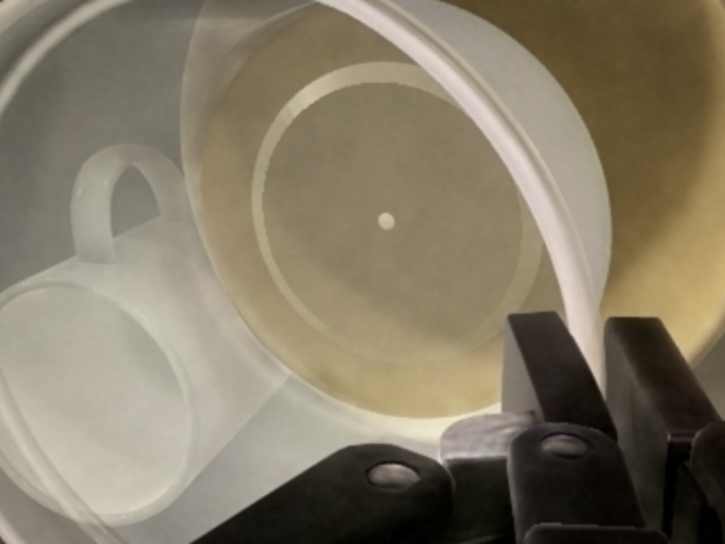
> So how far is point (314, 479) from point (555, 474)? Give it in mm. Digits only.
23
> I want the one farther from the camera, point (314, 479) or point (627, 344).
point (627, 344)
> If I drew a straight line from point (618, 324) to point (629, 263), how long would it be? Give it in mm. Digits only.
183
> Range to point (210, 541)? Give it in mm. Digits only.
107
